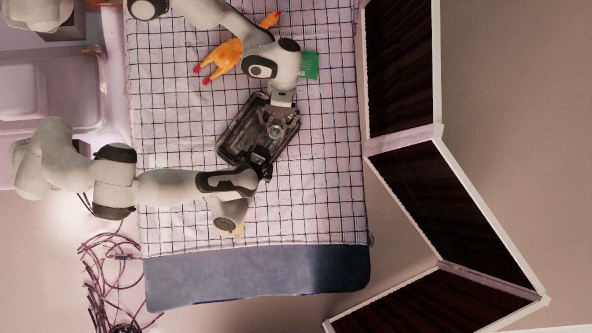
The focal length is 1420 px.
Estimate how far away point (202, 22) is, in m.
4.125
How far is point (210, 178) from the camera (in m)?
4.018
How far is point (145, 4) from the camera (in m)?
4.036
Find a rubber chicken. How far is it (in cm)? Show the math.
Location: (225, 51)
Edges: (212, 51), (228, 70)
Apparent size = sqrt((228 - 212)^2 + (70 - 51)^2) = 25 px
Actual size ≈ 7.9 cm
Distance from the camera = focal length * actual size / apparent size = 1420 * 7.9 / 25 = 448.7 cm
